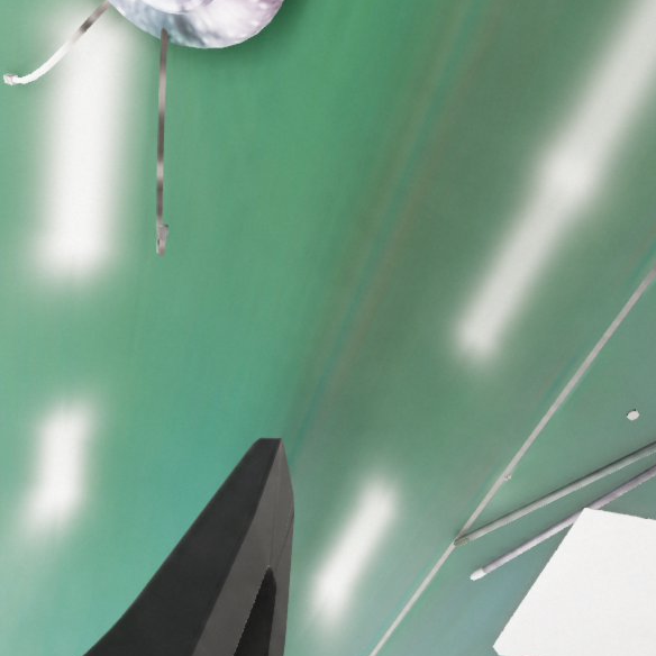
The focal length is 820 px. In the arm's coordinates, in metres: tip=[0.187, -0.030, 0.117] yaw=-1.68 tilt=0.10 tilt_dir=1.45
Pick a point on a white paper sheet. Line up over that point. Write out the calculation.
White paper sheet: at (604, 620)
Going straight down, the gripper lands at: (525, 89)
Offset right in the picture ≈ 0.049 m
Offset up in the picture ≈ -0.221 m
Picture right, in the arm's axes = (cos(yaw), sin(yaw)) = (cos(-1.68), sin(-1.68)) = (-0.109, -0.994)
Picture up, in the arm's axes = (-sin(yaw), cos(yaw)) = (0.994, -0.109)
Move = offset right × picture right + offset up × picture up = 0.049 × (-0.109, -0.994) + (-0.221) × (0.994, -0.109) = (-0.225, -0.025) m
Target = tip + move = (0.187, -0.030) + (-0.225, -0.025) = (-0.038, -0.055) m
Distance to move = √((-0.225)² + (-0.025)²) = 0.226 m
Lined up to begin with (within 0.02 m)? 0.226 ≥ 0.02, so no
